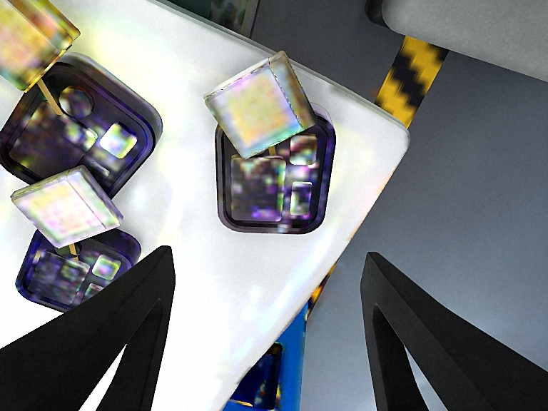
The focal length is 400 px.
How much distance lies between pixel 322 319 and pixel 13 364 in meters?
1.339

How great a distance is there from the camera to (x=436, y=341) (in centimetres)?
7.0

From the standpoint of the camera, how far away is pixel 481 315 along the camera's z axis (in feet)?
4.339

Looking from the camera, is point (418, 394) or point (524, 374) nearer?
point (524, 374)

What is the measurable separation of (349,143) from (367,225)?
995mm

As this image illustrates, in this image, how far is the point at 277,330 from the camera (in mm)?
207

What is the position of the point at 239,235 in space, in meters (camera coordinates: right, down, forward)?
(-0.015, 0.013, 0.171)

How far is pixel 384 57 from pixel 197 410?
799mm

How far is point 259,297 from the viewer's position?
193mm

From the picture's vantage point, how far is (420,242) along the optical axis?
114.7 centimetres

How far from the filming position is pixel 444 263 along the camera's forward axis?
1192 mm

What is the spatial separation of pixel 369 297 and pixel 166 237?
0.096m

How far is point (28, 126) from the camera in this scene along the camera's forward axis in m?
0.130

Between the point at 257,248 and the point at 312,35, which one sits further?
the point at 312,35

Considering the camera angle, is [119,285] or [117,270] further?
[117,270]

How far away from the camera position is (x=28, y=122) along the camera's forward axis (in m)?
0.130

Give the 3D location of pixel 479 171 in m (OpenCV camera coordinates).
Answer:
(0.515, -0.085, 1.014)
